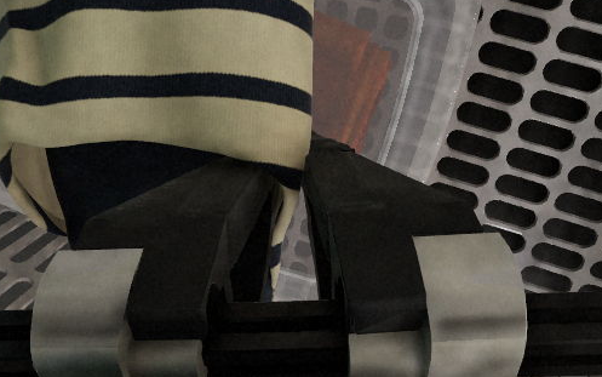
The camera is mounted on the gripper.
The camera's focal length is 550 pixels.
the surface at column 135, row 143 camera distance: 184mm.
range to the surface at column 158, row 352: 82mm.
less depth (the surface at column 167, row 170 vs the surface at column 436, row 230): The surface at column 436, row 230.
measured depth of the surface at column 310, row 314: 90mm.
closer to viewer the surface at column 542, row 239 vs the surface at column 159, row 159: The surface at column 159, row 159.
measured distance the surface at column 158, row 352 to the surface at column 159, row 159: 110mm.
